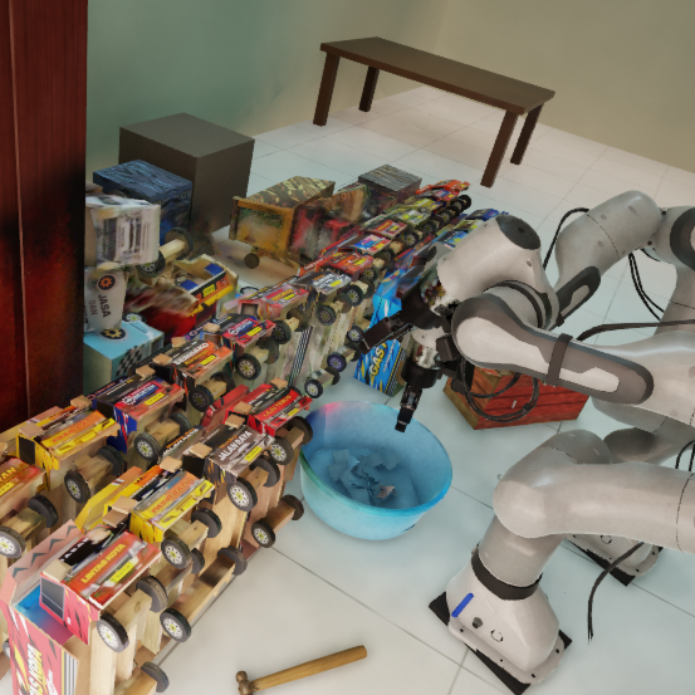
the red toy truck located at (74, 625) camera distance (inches): 29.9
range offset the blue basin located at (390, 469) behind the point at (489, 272) (inches): 19.7
camera range to the point at (179, 515) (inches): 33.2
